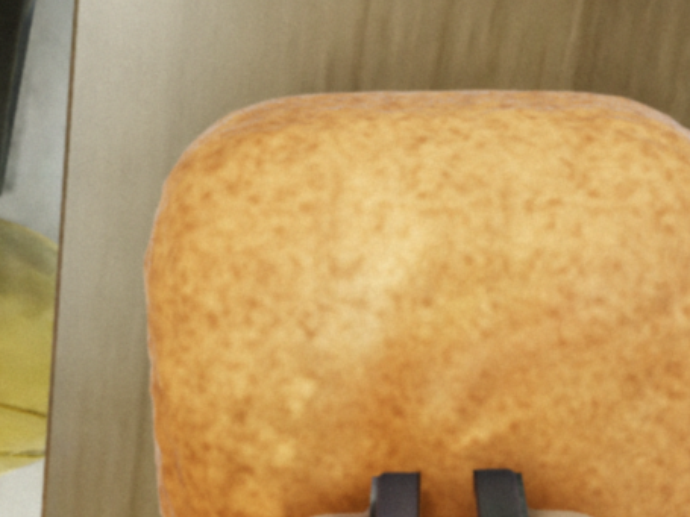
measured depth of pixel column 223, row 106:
26.1 cm
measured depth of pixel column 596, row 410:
17.6 cm
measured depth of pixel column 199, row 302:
18.3 cm
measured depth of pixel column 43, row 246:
97.5 cm
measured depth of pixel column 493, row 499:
17.1 cm
